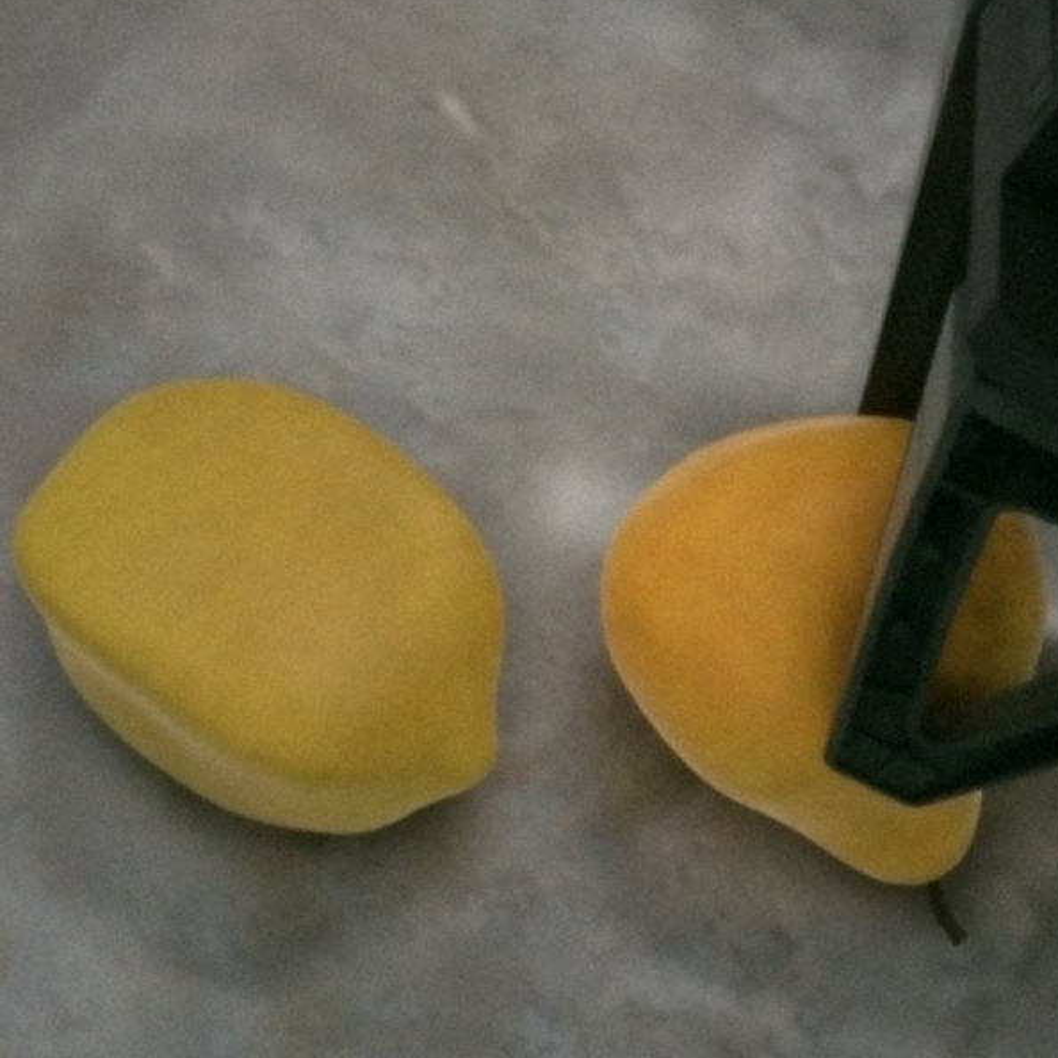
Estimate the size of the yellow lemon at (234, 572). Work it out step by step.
Physical span ≈ 6.9 cm
Endpoints: (76, 442), (483, 778)
Span in pixels = sqrt((483 - 76)^2 + (778 - 442)^2) = 528 px
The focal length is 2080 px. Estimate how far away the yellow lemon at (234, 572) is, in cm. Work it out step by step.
Depth = focal length * physical span / span in pixels = 2080 * 6.9 / 528 = 27.2 cm
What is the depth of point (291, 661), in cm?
25.6
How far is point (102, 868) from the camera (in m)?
0.284
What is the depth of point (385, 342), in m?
0.323
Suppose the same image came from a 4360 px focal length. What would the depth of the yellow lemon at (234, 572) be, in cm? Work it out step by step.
Depth = focal length * physical span / span in pixels = 4360 * 6.9 / 528 = 57.0 cm
